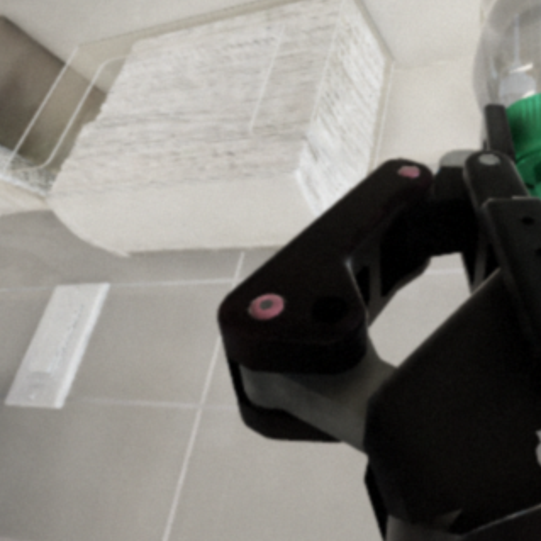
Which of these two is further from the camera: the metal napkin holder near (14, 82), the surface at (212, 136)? The metal napkin holder near (14, 82)
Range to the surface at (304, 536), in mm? Approx. 386mm
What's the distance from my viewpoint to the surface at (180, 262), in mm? Approx. 549mm
